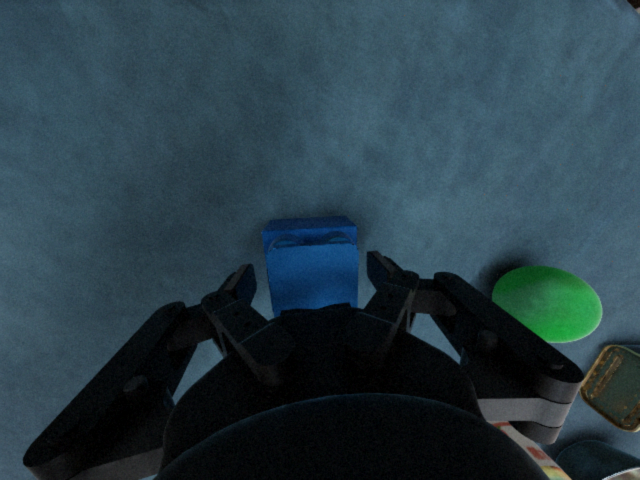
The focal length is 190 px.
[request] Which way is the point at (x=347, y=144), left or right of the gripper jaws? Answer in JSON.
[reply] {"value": "right"}
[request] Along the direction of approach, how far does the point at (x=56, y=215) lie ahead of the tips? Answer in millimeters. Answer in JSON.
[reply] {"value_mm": 23}
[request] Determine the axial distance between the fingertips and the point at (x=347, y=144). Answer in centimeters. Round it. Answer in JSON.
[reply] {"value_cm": 2}
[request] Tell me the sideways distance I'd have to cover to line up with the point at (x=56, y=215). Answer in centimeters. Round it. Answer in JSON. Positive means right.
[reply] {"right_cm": -19}
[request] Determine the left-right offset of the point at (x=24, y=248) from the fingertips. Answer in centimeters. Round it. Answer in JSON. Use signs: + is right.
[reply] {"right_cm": -22}
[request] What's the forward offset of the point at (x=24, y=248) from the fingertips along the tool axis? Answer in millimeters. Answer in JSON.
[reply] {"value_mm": 24}
